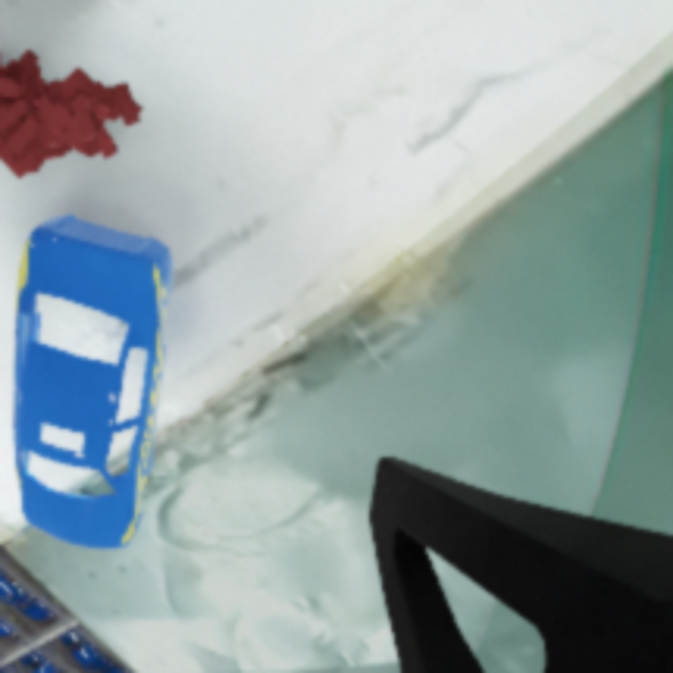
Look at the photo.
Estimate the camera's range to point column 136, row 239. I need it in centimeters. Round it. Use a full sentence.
Relative to the camera, point column 136, row 239 sits at a depth of 20 cm.
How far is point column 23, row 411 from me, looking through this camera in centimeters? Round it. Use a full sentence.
Point column 23, row 411 has a depth from the camera of 19 cm.
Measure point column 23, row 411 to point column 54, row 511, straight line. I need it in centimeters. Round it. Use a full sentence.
A straight line from point column 23, row 411 to point column 54, row 511 would be 5 cm long.
